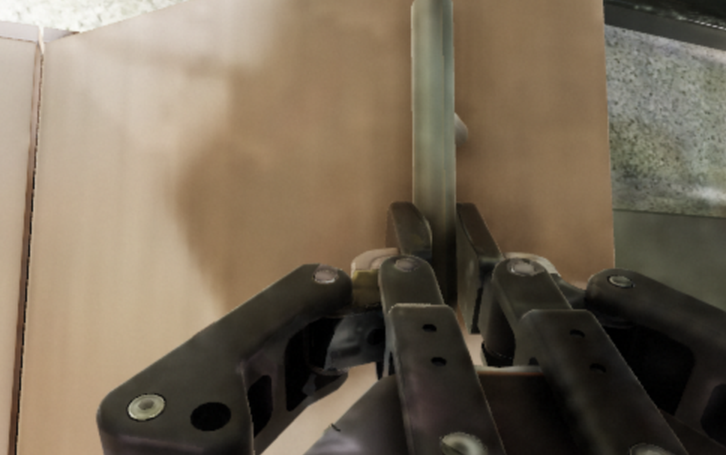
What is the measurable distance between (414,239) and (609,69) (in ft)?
2.673

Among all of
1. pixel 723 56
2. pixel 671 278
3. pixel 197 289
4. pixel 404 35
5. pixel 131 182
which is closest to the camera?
pixel 404 35

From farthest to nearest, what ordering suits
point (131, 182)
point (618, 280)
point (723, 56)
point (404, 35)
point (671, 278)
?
point (723, 56) > point (671, 278) > point (131, 182) > point (404, 35) > point (618, 280)

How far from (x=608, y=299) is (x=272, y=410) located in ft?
0.234

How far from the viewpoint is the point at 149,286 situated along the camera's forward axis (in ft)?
0.761

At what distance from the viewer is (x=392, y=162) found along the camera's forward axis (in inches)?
7.70

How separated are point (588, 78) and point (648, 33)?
808 millimetres

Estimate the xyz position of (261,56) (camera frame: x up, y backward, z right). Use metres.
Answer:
(0.068, -0.223, -0.040)

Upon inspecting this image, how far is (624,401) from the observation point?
84 mm

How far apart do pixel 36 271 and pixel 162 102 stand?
10.4 centimetres

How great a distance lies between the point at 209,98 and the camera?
0.757 feet

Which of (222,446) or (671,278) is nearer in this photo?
(222,446)

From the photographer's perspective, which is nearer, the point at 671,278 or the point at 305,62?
the point at 305,62

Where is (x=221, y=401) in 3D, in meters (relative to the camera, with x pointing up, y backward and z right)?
(-0.026, -0.084, -0.022)

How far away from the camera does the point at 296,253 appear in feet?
0.677

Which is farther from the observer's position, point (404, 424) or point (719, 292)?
point (719, 292)

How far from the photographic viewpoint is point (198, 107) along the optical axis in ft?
0.763

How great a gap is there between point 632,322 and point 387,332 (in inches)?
2.08

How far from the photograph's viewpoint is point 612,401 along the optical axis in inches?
3.29

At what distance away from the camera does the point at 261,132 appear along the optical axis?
0.218m

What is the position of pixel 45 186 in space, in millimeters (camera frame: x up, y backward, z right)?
(20, -265, -154)

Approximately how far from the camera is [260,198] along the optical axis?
0.706ft
